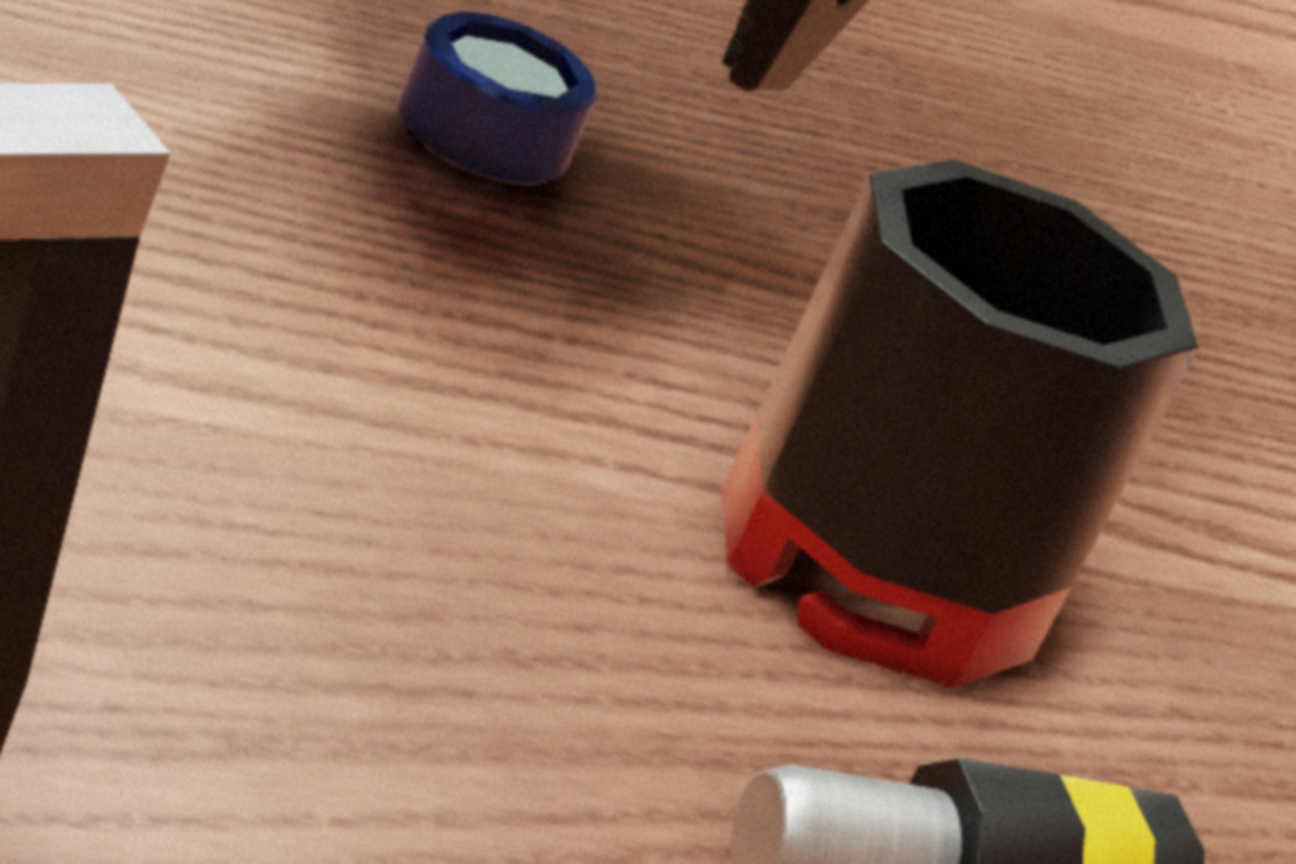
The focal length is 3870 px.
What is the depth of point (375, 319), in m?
0.46
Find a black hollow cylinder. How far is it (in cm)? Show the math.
Position in the image: (908, 377)
Opposite edges: (847, 656), (1063, 197)
Apparent size = sqrt((1063 - 847)^2 + (656 - 197)^2) = 507 px
Actual size: about 5.9 cm
Distance from the camera = focal length * actual size / apparent size = 3870 * 5.9 / 507 = 45.0 cm
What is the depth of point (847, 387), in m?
0.42
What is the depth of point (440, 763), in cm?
38.9
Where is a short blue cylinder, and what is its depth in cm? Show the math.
Position in the image: (506, 72)
Opposite edges: (412, 64), (583, 132)
Apparent size = sqrt((583 - 412)^2 + (132 - 64)^2) = 184 px
Actual size: about 2.4 cm
Distance from the camera = focal length * actual size / apparent size = 3870 * 2.4 / 184 = 50.5 cm
